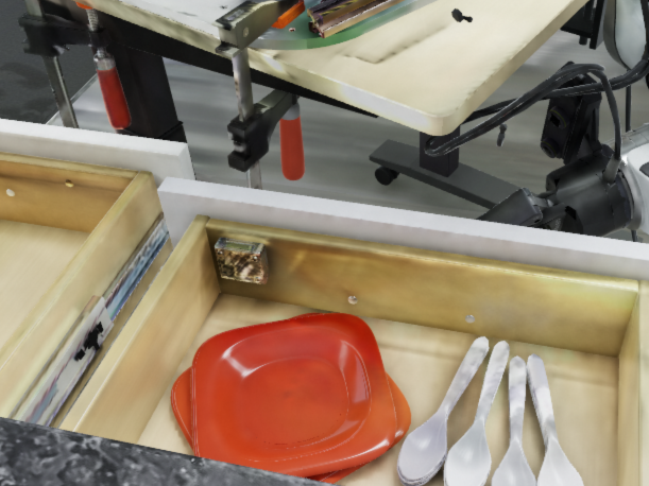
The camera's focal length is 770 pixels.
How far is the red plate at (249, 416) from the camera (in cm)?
57.8
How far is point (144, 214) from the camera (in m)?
0.704
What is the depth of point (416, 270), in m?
0.627
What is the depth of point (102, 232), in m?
0.644
